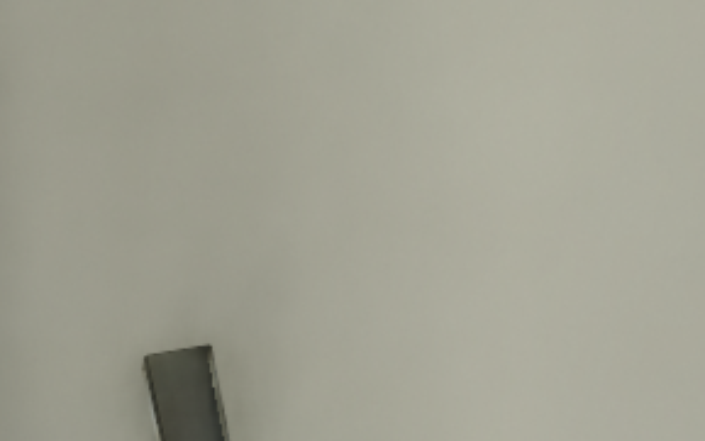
> the depth at the grey u-shaped channel at column 169, row 378?
[A] 9.5 cm
[B] 32.5 cm
[C] 60.1 cm
[D] 17.6 cm
[D] 17.6 cm
> the depth at the point at column 101, row 386?
[A] 55.1 cm
[B] 31.1 cm
[C] 17.5 cm
[C] 17.5 cm
> the depth at the point at column 667, row 288?
[A] 84.2 cm
[B] 38.8 cm
[C] 17.9 cm
[C] 17.9 cm
> the depth at the point at column 18, row 8?
[A] 67.2 cm
[B] 15.6 cm
[C] 139.4 cm
[D] 32.4 cm
[B] 15.6 cm
> the depth at the point at column 435, row 113?
[A] 16.7 cm
[B] 5.9 cm
[C] 9.9 cm
[D] 3.5 cm
[A] 16.7 cm
> the depth at the point at column 479, row 144?
[A] 35.0 cm
[B] 8.1 cm
[C] 72.7 cm
[D] 16.9 cm
[D] 16.9 cm
